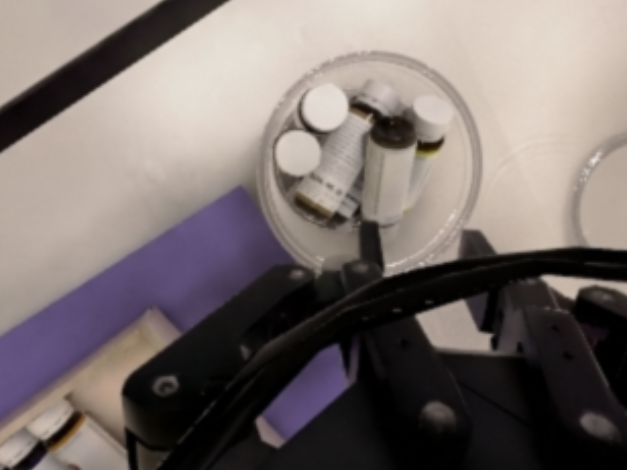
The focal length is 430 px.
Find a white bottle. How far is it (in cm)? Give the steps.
Pixel: (379, 200)
Endpoints: (364, 168), (410, 174)
Apparent size = sqrt((410 - 364)^2 + (174 - 168)^2) = 46 px
Physical size ≈ 2.3 cm
Distance from the camera = focal length * physical size / apparent size = 430 * 2.3 / 46 = 21.5 cm
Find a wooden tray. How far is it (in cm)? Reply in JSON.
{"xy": [98, 395], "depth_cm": 27.4}
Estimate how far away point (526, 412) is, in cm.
8.0
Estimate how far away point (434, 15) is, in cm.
28.4
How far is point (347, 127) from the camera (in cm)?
22.4
